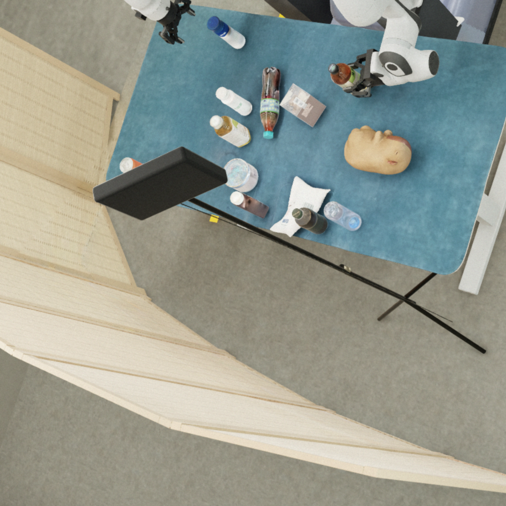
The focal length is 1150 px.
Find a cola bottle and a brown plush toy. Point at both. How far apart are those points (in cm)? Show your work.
Cola bottle: pixel (271, 82), depth: about 378.5 cm
Brown plush toy: pixel (393, 151), depth: about 345.2 cm
Difference across the image: about 45.3 cm
Depth difference = 378.5 - 345.2 = 33.3 cm
Straight-line distance = sqrt(difference across the image^2 + depth difference^2) = sqrt(45.3^2 + 33.3^2) = 56.2 cm
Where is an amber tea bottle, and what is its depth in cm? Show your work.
Location: (235, 132)
Edges: (228, 141), (239, 123)
Apparent size = sqrt((239 - 228)^2 + (141 - 123)^2) = 21 px
Real size: about 7.0 cm
Depth = focal length * real size / apparent size = 1150 * 7.0 / 21 = 383.3 cm
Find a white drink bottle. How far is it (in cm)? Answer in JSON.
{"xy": [234, 102], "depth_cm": 377.6}
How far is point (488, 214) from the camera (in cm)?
407.0
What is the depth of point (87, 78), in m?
4.94
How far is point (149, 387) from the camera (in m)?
3.13
